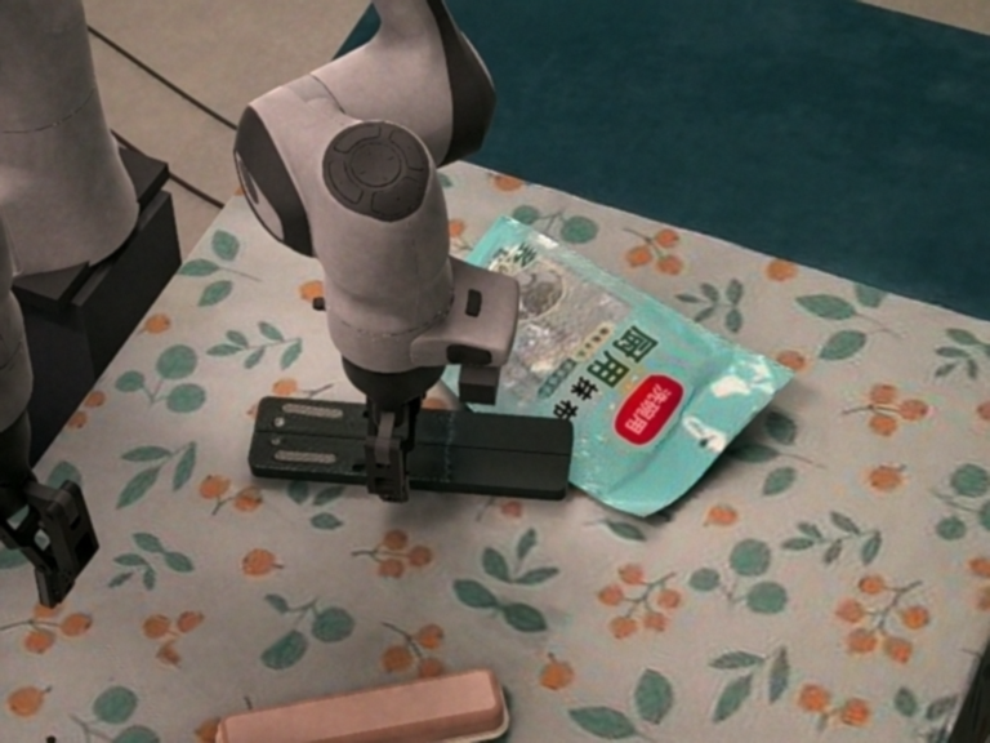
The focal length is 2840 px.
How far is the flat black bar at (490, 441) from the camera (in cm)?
219.0
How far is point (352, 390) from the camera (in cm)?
215.7
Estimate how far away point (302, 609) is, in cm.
201.7
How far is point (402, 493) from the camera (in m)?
2.018
